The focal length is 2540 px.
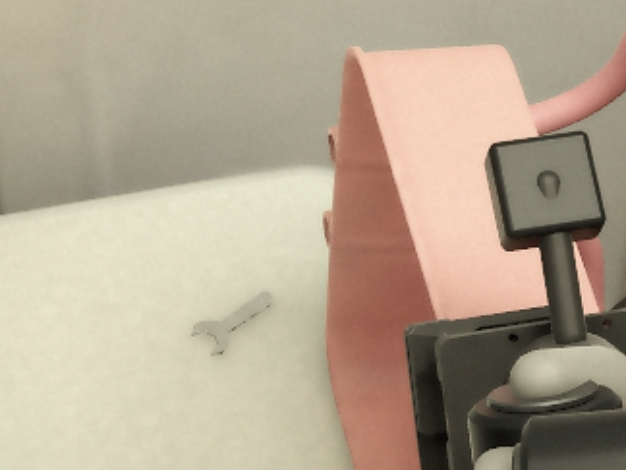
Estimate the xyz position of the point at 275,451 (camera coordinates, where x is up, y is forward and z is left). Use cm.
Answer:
(-12.1, 142.5, 2.1)

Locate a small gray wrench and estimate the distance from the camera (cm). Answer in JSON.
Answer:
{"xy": [217, 331], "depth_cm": 147.0}

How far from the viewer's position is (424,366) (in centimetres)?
105.7

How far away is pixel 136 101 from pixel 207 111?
52 mm

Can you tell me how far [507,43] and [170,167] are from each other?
235 millimetres

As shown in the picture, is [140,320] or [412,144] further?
[140,320]

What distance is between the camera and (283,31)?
1.596 m

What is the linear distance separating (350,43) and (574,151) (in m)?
0.608

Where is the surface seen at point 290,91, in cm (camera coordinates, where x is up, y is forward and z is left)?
(9.2, 164.4, 1.4)

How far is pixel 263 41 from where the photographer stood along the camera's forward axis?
1.598 metres

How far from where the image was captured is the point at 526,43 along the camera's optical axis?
5.488 feet

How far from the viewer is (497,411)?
93.7cm

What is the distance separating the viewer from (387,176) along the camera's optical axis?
133.1 cm

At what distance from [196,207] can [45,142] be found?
0.134 meters

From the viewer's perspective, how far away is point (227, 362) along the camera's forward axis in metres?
1.461

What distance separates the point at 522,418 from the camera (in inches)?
36.31

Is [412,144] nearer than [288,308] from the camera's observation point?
Yes
